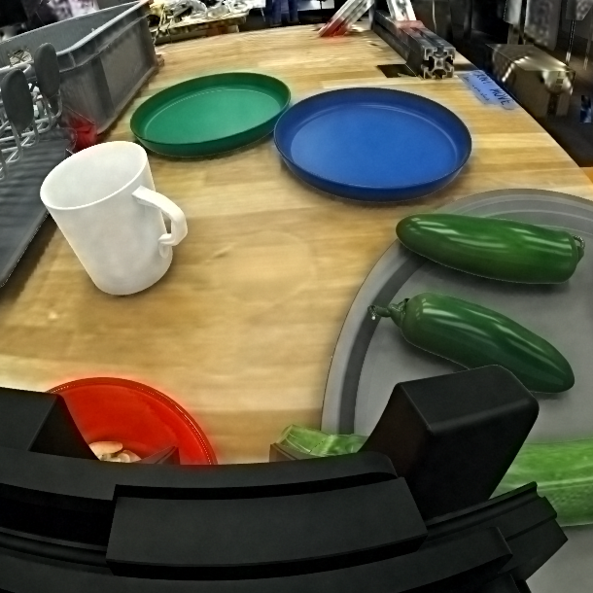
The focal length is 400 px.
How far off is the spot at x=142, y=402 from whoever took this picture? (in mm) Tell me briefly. I'd say 167 millimetres.
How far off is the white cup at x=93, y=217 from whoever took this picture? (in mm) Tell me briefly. I'd say 199 millimetres.
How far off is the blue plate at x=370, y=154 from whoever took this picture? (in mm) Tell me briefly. I'd say 345 millimetres.
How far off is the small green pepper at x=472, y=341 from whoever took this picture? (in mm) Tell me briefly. I'd say 194 millimetres.
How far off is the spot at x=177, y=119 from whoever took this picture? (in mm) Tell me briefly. I'd say 417 millimetres.
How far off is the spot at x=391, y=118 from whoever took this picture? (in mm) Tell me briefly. I'd say 386 millimetres.
